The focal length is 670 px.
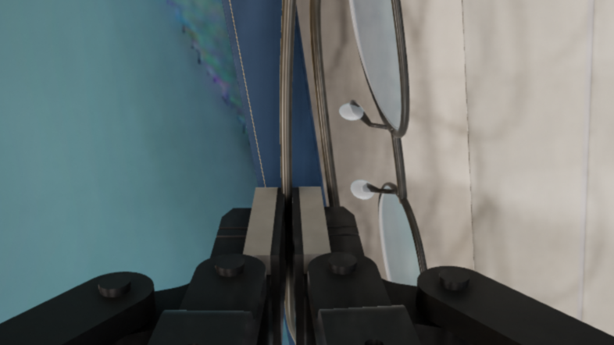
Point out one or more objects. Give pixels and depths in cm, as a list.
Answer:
- eyeglasses [383, 72]: 15.7 cm

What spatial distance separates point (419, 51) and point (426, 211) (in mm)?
46

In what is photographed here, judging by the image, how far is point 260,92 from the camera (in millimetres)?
164

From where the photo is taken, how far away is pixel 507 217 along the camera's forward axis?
0.183m

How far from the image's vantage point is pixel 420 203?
7.53 inches

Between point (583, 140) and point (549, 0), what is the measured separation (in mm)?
36

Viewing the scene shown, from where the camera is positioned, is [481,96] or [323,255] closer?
[323,255]

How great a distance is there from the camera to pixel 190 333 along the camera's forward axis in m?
0.088

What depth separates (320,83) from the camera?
0.485 ft

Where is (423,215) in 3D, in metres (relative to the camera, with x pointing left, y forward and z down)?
(-0.034, 0.193, 0.012)

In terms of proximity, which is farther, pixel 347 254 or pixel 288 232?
pixel 288 232

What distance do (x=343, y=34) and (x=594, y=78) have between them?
0.208 feet

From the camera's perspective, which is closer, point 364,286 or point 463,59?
point 364,286

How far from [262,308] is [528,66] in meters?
0.094

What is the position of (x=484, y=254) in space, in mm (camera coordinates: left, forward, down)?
(-51, 191, 24)

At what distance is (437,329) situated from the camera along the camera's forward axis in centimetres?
10.7

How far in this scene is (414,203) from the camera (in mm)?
192

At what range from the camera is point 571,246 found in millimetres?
179
